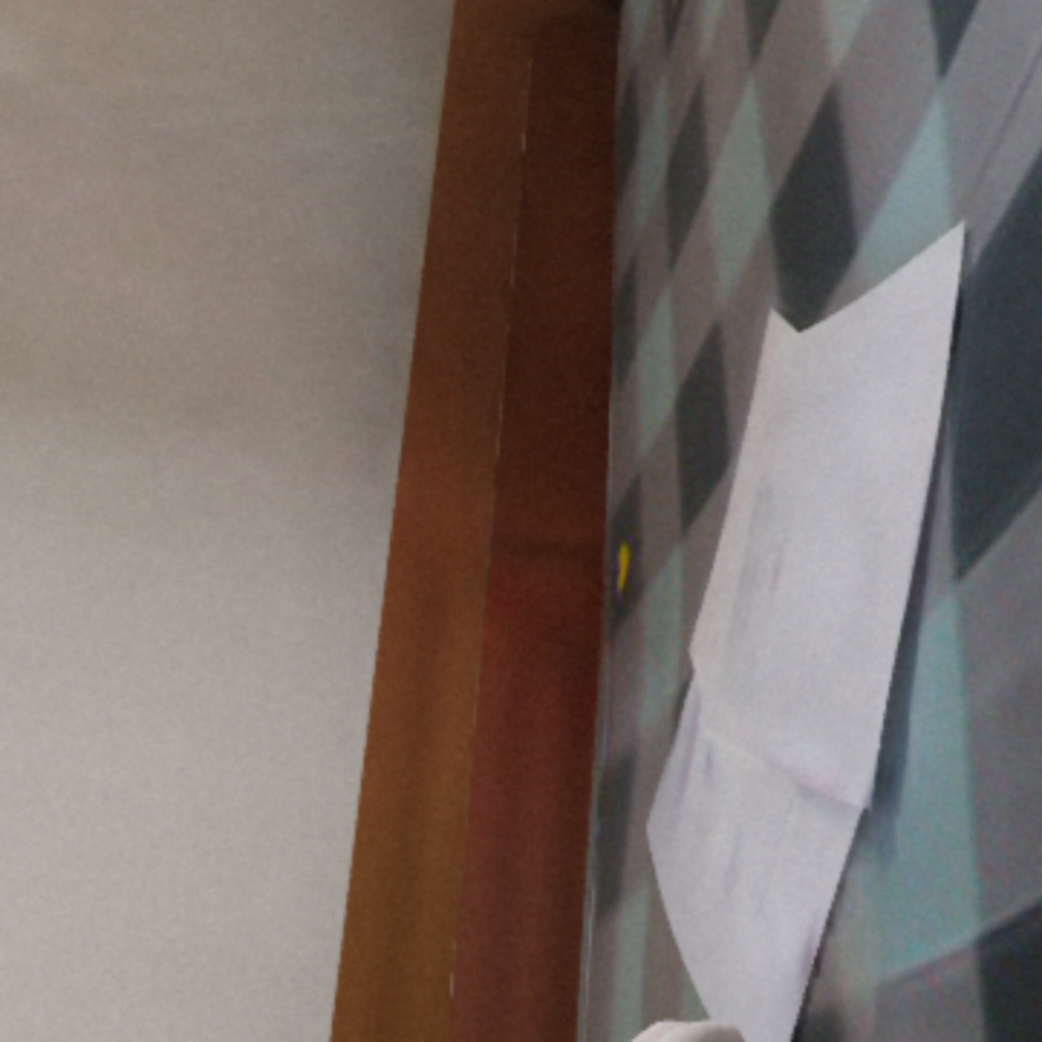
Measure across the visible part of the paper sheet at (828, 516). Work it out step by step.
True span ≈ 21.3 cm
Edge pixels: (783, 772), (869, 291)
Span in the image = √((869 - 783)² + (772 - 291)²) = 489 px
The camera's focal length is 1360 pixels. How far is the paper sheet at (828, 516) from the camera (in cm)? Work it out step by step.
Depth = focal length × true span / span in the image = 1360 × 21.3 / 489 = 59.2 cm
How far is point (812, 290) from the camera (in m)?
0.69
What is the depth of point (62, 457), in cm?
121.0
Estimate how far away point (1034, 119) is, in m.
0.43
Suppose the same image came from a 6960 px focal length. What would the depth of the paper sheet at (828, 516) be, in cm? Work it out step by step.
Depth = focal length × true span / span in the image = 6960 × 21.3 / 489 = 303.2 cm
